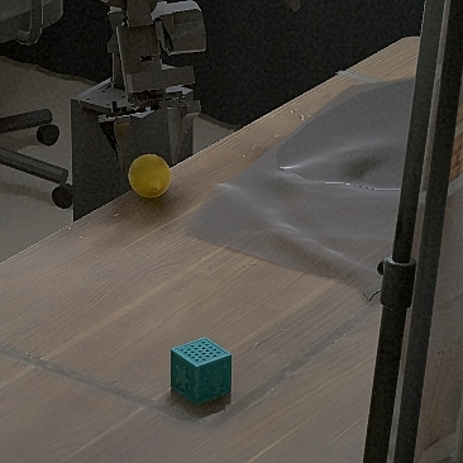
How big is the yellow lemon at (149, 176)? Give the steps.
Actual size ≈ 6.2 cm
Edge pixels: (149, 154), (149, 197)
Size in pixels = 197 - 154 = 43 px
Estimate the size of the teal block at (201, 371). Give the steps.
Actual size ≈ 8.2 cm
Edge pixels: (201, 339), (201, 403)
Size in pixels = 403 - 339 = 64 px
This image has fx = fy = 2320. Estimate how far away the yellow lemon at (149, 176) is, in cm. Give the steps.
Depth = focal length · actual size / size in pixels = 2320 · 6.2 / 43 = 334.5 cm
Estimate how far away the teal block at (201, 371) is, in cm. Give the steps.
Depth = focal length · actual size / size in pixels = 2320 · 8.2 / 64 = 297.2 cm
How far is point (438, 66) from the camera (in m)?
2.312
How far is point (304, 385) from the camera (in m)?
2.840
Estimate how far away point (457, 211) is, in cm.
245.4
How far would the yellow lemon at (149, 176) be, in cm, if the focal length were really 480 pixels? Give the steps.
Depth = focal length · actual size / size in pixels = 480 · 6.2 / 43 = 69.2 cm
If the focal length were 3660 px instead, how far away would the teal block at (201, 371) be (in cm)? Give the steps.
Depth = focal length · actual size / size in pixels = 3660 · 8.2 / 64 = 468.9 cm
